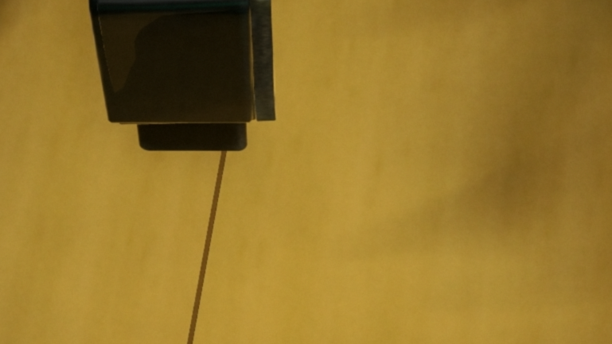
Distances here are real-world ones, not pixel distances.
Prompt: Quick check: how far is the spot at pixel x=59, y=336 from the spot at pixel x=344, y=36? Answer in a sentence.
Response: The vector from the spot at pixel x=59, y=336 to the spot at pixel x=344, y=36 has a length of 0.101 metres.

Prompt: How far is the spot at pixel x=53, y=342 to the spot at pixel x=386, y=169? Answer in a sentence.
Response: The segment joining the spot at pixel x=53, y=342 and the spot at pixel x=386, y=169 has a length of 0.085 metres.

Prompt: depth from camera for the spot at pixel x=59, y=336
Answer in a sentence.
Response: The spot at pixel x=59, y=336 sits 0.699 metres from the camera.

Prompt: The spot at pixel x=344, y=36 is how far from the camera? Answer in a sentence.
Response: The distance between the lens and the spot at pixel x=344, y=36 is 0.737 metres.

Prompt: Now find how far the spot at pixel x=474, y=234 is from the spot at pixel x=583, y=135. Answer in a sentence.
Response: A straight line from the spot at pixel x=583, y=135 to the spot at pixel x=474, y=234 would be 0.036 metres long.

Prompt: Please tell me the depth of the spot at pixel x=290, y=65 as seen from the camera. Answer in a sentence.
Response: The spot at pixel x=290, y=65 appears at a camera distance of 0.734 metres.

